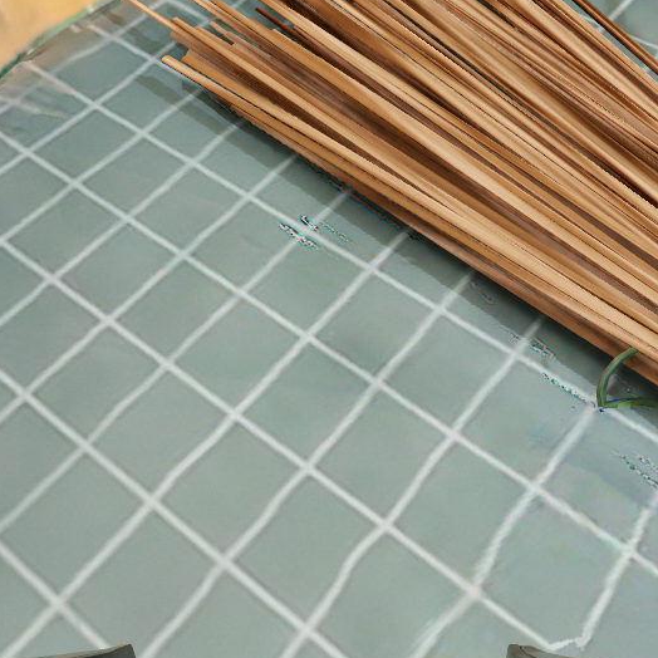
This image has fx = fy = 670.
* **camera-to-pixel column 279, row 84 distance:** 36.3 centimeters
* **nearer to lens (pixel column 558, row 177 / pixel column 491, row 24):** pixel column 558, row 177
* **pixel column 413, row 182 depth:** 32.1 centimeters
